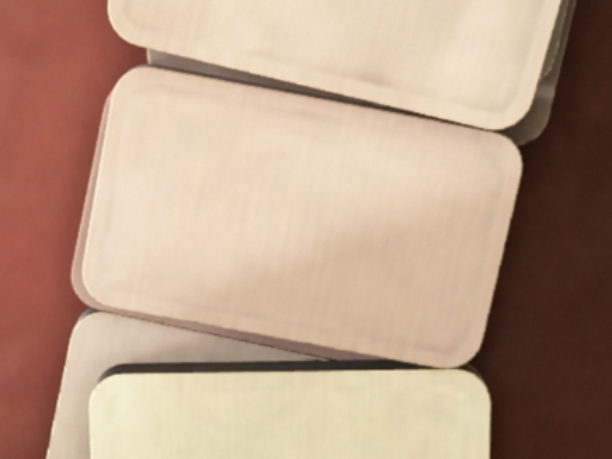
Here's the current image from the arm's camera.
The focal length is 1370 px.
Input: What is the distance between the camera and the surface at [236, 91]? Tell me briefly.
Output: Maybe 15.5 centimeters.
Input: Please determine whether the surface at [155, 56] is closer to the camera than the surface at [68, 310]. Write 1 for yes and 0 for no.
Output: 1
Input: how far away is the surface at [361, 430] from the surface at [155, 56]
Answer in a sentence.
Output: The distance is about 5.1 centimeters.
